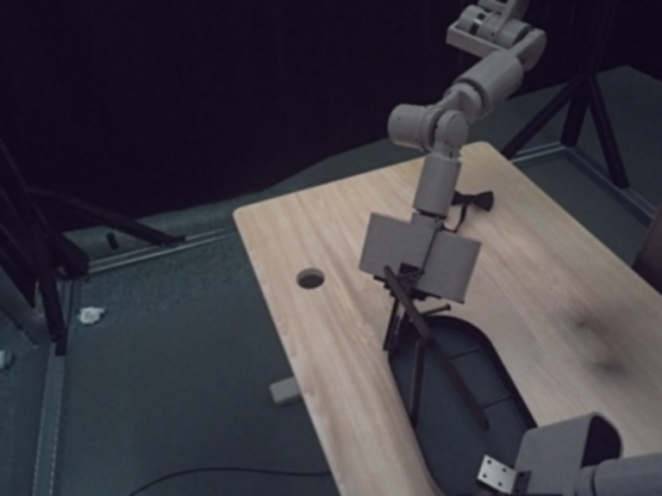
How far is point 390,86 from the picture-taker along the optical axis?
7.544 feet

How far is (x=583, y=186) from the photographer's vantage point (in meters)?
2.102

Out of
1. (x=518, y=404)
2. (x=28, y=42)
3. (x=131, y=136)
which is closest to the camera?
(x=518, y=404)

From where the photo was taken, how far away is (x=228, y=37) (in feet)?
5.924

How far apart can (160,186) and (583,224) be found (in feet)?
5.156

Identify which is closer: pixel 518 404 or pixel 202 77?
pixel 518 404

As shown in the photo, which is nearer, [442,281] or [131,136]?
[442,281]

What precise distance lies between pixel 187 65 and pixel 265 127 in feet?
1.251

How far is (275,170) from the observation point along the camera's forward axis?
2.189 meters

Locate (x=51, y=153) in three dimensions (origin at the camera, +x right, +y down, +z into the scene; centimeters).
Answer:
(-97.3, -32.8, 187.5)

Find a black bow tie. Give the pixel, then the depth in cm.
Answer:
(487,197), 105.6 cm

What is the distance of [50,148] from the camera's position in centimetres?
186.4

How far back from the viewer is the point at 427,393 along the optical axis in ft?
2.485

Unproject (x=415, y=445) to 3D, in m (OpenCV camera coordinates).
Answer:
(0.109, 0.253, 0.689)

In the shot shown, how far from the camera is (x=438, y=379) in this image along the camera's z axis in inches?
30.41

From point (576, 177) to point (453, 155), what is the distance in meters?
1.614

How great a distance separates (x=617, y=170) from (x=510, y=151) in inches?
15.22

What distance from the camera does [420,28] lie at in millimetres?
2196
